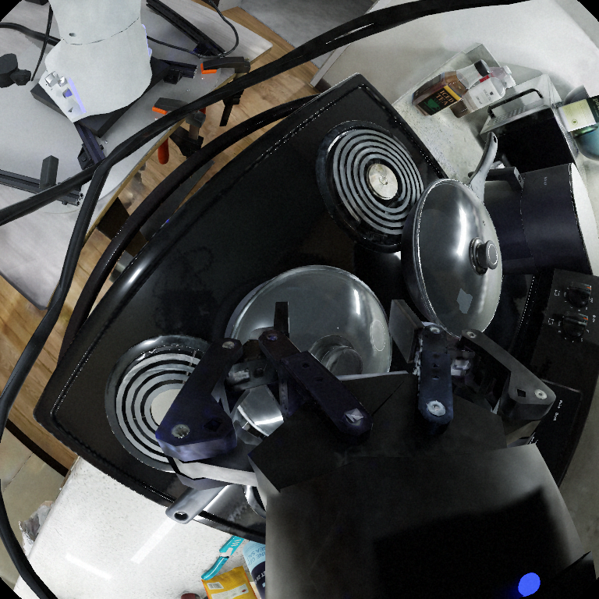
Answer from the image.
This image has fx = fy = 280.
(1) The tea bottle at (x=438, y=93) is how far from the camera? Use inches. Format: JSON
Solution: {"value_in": 17.8}
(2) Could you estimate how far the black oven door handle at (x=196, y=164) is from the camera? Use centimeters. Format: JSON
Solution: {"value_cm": 36.6}
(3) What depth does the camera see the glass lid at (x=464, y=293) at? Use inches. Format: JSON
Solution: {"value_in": 14.6}
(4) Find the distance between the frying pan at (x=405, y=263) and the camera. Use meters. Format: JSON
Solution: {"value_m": 0.383}
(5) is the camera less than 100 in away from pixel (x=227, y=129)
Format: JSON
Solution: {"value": true}
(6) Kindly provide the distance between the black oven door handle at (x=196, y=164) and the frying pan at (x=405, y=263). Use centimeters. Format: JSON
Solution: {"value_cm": 34.0}
